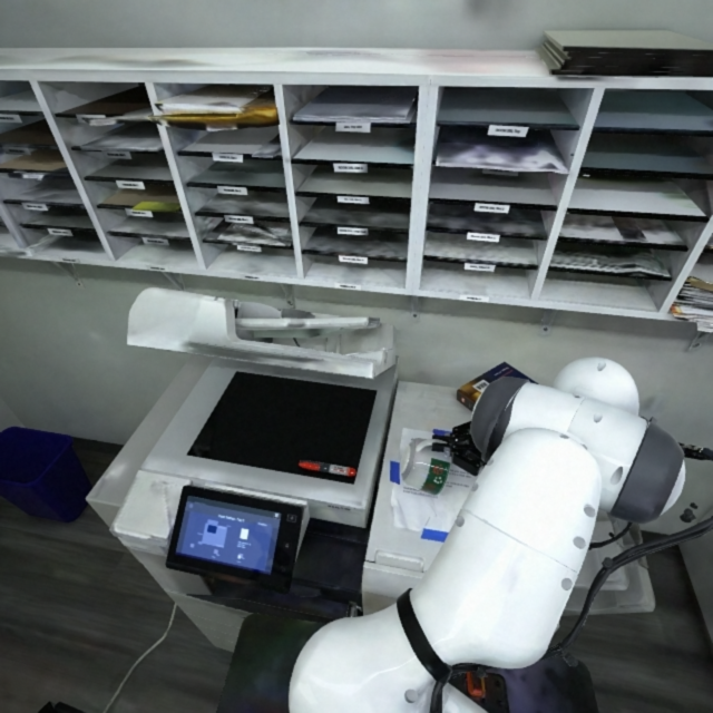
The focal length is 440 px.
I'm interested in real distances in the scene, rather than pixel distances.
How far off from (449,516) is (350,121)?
0.834 metres

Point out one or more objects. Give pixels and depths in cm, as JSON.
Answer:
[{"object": "document feeder", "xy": [222, 318], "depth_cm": 90.6}, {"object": "letters", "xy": [214, 101], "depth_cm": 78.8}]

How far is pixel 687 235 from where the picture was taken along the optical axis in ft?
2.647

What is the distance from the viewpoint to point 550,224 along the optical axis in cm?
82.3

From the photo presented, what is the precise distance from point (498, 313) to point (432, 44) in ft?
2.323

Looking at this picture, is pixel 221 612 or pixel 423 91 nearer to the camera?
pixel 423 91

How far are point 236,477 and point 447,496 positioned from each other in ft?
1.654

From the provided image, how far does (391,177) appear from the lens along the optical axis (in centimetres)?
92.5

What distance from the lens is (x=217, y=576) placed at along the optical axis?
3.097 feet

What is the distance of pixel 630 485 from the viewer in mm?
419

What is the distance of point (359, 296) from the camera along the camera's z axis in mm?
1372

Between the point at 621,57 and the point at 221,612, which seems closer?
the point at 621,57

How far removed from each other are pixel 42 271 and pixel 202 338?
1083 millimetres

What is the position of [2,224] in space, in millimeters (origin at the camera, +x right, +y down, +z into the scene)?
(-877, -327, 1084)

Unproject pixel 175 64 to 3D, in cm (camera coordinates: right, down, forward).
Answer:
(-34.0, -54.9, 82.1)

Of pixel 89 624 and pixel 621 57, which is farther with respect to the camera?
pixel 89 624

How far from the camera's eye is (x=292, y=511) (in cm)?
95.0

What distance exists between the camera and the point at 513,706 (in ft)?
2.283
